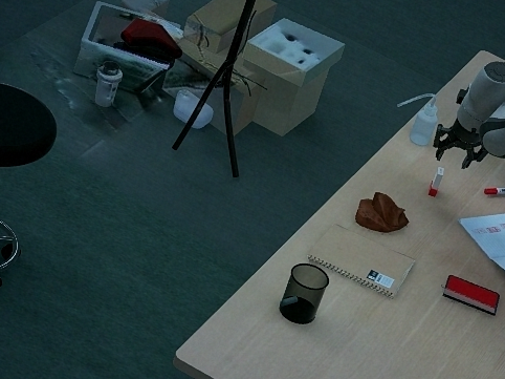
At its longest, the black mesh pen holder at <306, 301> measures roughly 0.4 feet.
Measured from the camera, the closer of the white squeeze bottle at <426, 123> and the black mesh pen holder at <306, 301> is the black mesh pen holder.
Seen from the camera, the brown spiral notebook at <367, 265> lies at a depth of 11.2 feet.
